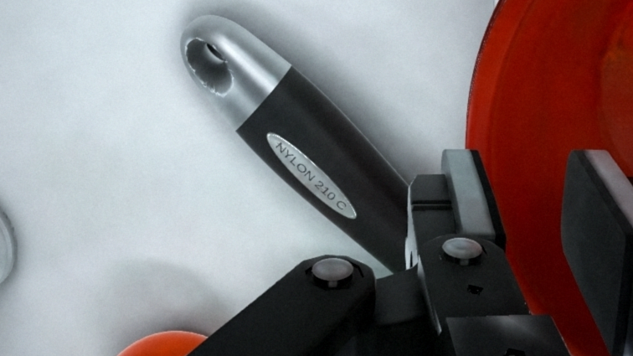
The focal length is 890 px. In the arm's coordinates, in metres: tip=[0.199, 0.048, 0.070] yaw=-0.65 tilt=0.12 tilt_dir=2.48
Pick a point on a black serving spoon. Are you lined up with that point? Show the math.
Black serving spoon: at (352, 165)
Spot straight below the gripper: (510, 94)
Error right in the picture ~ -0.043 m
Error up in the picture ~ -0.035 m
Picture right, in the arm's axes = (cos(yaw), sin(yaw)) = (cos(-0.65), sin(-0.65)) = (0.796, -0.605)
Picture up, in the arm's axes = (-sin(yaw), cos(yaw)) = (0.605, 0.796)
Move = error right * picture right + error up * picture up = -0.043 * (0.796, -0.605) + (-0.035) * (0.605, 0.796) = (-0.055, -0.002) m
New position = tip + move = (0.199, 0.048) + (-0.055, -0.002) = (0.144, 0.046) m
Distance to move = sqrt((-0.055)**2 + (-0.002)**2) = 0.055 m
Lined up (within 0.02 m)? 0.055 >= 0.02, so no
